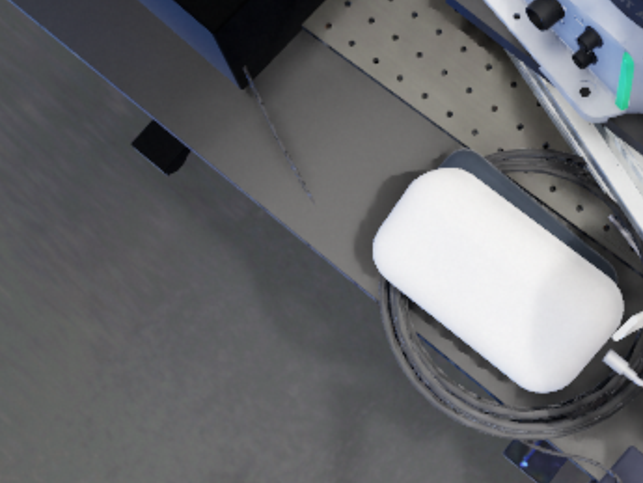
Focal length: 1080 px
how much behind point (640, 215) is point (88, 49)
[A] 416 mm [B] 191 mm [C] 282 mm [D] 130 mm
D
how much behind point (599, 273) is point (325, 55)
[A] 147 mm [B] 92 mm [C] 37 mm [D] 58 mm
A
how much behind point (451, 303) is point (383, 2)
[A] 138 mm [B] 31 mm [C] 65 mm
A
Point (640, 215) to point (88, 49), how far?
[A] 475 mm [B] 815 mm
A
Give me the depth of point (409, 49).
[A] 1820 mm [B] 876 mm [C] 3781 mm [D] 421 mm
B
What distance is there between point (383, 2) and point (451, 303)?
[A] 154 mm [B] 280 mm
B
